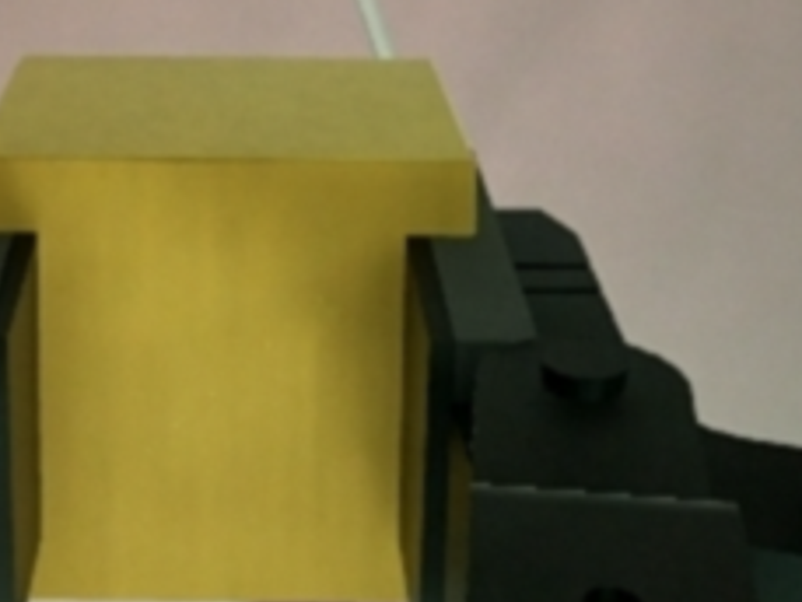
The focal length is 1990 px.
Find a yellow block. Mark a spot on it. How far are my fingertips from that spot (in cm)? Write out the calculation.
Where the fingertips would meet: at (223, 296), depth ≈ 15.2 cm
Yellow block: at (236, 470), depth ≈ 13.8 cm
Forward = object depth - fingertip depth = 13.8 - 15.2 = -1.4 cm
Right of the fingertips ≈ 0.1 cm
Down from the fingertips ≈ 1.0 cm
Distance = sqrt(forward^2 + right^2 + down^2) = sqrt((-1.4)^2 + 0.1^2 + 1.0^2) = 1.7 cm
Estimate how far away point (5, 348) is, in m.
0.120
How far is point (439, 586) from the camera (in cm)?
12.4
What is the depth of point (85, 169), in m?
0.134
